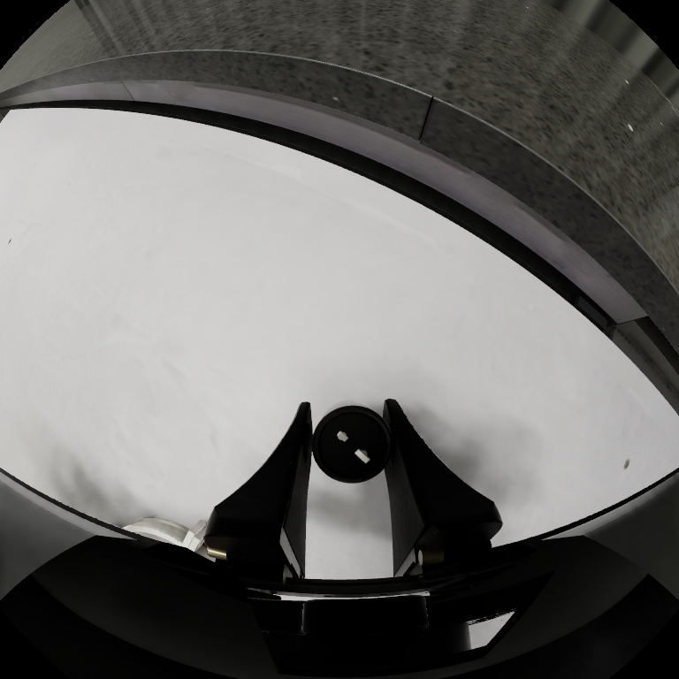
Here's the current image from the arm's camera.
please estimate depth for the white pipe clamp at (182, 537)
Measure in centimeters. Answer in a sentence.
From where the picture was taken, the white pipe clamp at (182, 537) is about 15.6 cm away.
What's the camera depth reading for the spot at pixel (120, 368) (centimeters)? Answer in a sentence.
Along the camera's viewing axis, the spot at pixel (120, 368) is 18.5 cm out.
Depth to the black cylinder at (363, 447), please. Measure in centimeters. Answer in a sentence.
The z-distance from the camera to the black cylinder at (363, 447) is 10.0 cm.
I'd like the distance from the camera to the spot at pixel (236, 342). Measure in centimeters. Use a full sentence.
The distance between the camera and the spot at pixel (236, 342) comes out to 18.7 cm.
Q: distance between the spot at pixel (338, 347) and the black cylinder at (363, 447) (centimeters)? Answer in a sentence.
From the spot at pixel (338, 347) to the black cylinder at (363, 447) it is 9.3 cm.
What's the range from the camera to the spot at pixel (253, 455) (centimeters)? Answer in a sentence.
The scene depth at the spot at pixel (253, 455) is 17.7 cm.
